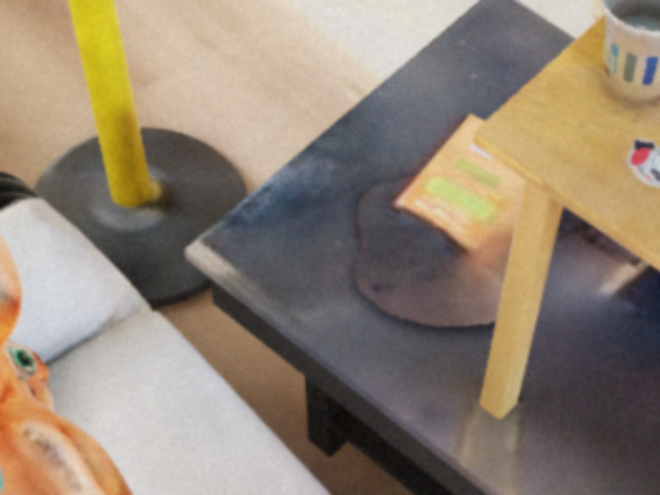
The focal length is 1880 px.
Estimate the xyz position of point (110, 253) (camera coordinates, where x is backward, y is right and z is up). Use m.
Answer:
(-2.883, -0.337, -0.009)

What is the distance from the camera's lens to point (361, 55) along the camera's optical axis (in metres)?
3.170

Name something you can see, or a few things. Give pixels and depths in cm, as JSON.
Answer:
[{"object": "dark brown mat", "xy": [450, 245], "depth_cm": 243.2}, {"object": "striped cup", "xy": [659, 55], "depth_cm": 181.6}]

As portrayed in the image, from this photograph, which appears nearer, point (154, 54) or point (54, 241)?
point (54, 241)

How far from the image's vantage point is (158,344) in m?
2.427

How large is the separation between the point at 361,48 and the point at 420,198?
0.767 m

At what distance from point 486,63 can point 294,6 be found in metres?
0.694

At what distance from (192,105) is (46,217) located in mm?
782

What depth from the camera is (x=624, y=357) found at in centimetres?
234.1

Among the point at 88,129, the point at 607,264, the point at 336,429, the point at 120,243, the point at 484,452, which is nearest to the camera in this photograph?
the point at 484,452

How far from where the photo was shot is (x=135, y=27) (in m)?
3.219

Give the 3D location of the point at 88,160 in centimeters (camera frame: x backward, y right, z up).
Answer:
(-299.5, -38.6, 13.9)

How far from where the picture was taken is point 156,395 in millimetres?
2372

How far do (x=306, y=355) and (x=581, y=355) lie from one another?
1.167 feet

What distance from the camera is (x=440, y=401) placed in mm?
2309

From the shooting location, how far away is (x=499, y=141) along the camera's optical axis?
186.1cm

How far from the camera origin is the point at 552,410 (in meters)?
2.299

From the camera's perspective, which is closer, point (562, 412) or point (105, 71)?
point (562, 412)
